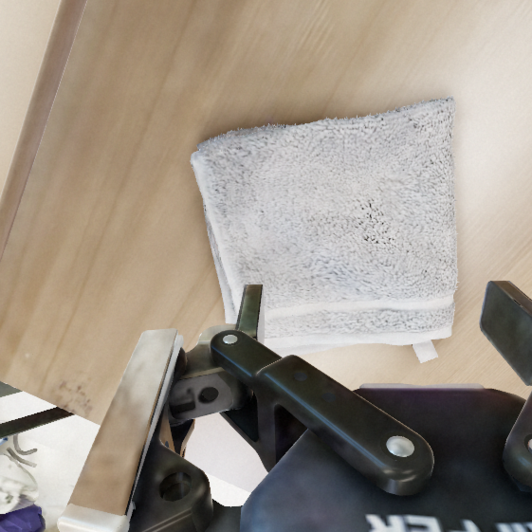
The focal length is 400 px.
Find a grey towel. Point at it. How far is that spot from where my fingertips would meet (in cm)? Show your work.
Where the fingertips would meet: pixel (368, 288), depth ≈ 16.8 cm
Grey towel: pixel (331, 225), depth ≈ 26.9 cm
Ahead = object depth - fingertip depth = 26.9 - 16.8 = 10.1 cm
Right of the fingertips ≈ 0.0 cm
Down from the fingertips ≈ -4.4 cm
Total distance = √(ahead² + right² + down²) = √(10.1² + 0.0² + (-4.4)²) = 11.0 cm
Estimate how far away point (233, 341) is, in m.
0.11
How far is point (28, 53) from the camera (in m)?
0.14
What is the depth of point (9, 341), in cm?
35.3
